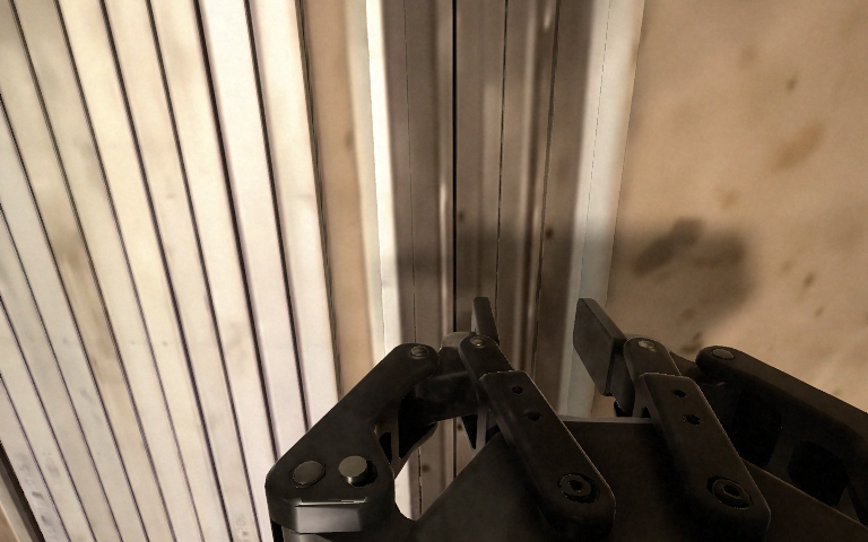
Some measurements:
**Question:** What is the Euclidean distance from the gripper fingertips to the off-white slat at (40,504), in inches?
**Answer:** Measured at the fingertips, my distance to the off-white slat at (40,504) is 15.4 in.

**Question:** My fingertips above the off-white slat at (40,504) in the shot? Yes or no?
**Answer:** Yes.

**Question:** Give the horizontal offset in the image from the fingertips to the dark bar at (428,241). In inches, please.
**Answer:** With respect to the gripper tips, the lateral displacement of the dark bar at (428,241) is 1.8 in left.

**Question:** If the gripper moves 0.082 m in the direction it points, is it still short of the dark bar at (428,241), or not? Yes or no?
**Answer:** no

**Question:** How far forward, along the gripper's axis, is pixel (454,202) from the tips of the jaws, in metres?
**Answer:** For the fingertips to be even with pixel (454,202), the arm must advance 0.068 m.

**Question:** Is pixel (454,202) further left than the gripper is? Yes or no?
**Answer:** yes

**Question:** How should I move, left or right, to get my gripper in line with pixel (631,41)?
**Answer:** In this image, pixel (631,41) sits on the gripper's right.

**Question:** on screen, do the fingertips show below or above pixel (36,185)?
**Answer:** In the frame, the fingertips are below pixel (36,185).

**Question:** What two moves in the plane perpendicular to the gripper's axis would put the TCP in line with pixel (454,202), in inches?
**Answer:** The alignment correction needed for pixel (454,202) in gripper coordinates is 1.2 in left and 1.4 in up.

